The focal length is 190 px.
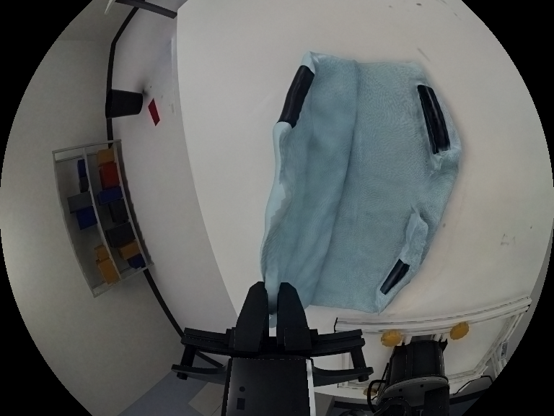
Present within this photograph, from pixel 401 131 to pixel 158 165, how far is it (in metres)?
1.906

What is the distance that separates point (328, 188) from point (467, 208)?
16.1 cm

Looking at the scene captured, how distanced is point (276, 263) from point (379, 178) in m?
0.130

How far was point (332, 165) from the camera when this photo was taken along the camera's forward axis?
0.544 ft

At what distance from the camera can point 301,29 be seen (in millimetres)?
155

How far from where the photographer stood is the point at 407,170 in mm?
151

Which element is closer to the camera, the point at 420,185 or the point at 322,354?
the point at 322,354

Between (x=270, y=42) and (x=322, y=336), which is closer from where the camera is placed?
(x=322, y=336)

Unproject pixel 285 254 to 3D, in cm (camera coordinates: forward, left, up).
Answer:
(13.8, -0.6, -3.4)

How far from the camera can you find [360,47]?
0.138 m

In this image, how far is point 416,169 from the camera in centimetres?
14.6

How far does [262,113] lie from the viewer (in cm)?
21.0

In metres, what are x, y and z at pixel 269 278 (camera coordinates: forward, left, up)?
(0.112, 0.005, -0.043)

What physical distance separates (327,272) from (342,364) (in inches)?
8.28

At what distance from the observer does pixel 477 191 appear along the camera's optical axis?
0.122 meters

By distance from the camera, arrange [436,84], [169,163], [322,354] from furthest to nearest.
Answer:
[169,163] → [436,84] → [322,354]

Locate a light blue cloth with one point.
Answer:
(366, 179)

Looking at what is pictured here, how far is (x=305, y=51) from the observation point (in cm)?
16.4
